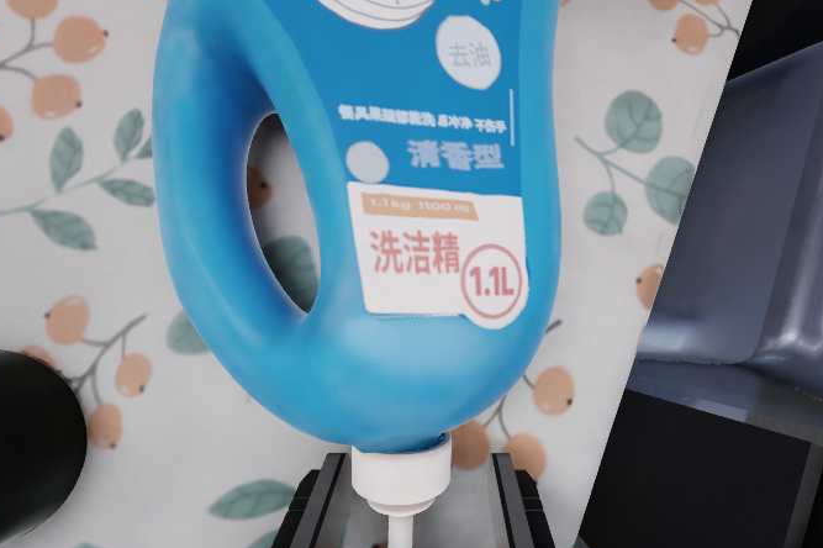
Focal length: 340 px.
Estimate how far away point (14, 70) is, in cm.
14.5
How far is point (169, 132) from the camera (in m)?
0.10
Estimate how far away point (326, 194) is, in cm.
8.7
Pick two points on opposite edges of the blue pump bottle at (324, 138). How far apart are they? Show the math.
True size ≈ 12.2 cm
Opposite edges: (152, 135), (556, 144)
Size in the image = √((556 - 152)² + (144 - 135)²) = 404 px
